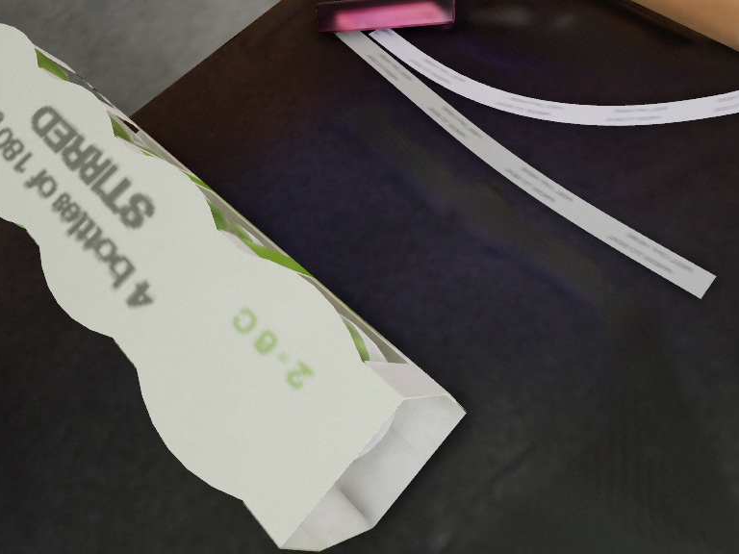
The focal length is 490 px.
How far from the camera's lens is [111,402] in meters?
0.253

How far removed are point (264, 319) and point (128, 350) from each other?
1.66 inches

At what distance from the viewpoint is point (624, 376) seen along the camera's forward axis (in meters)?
0.201

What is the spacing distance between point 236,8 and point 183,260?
5.906ft

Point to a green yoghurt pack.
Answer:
[261,365]

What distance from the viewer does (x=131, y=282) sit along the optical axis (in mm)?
152

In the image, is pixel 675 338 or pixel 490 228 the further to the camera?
pixel 490 228

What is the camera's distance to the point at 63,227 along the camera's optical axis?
0.169 metres

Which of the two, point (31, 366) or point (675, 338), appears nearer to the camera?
point (675, 338)

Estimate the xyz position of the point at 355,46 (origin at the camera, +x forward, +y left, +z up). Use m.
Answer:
(0.317, 0.008, 0.149)

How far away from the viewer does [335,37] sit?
32.8 cm

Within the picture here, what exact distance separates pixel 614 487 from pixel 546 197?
5.28 inches

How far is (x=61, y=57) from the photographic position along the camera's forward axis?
5.789ft

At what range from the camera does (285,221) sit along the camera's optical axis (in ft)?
0.901

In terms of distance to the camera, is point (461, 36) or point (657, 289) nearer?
point (657, 289)

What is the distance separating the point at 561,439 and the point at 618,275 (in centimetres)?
7.9

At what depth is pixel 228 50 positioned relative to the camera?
347mm

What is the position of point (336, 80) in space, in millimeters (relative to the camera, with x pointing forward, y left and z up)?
(311, 20, 125)
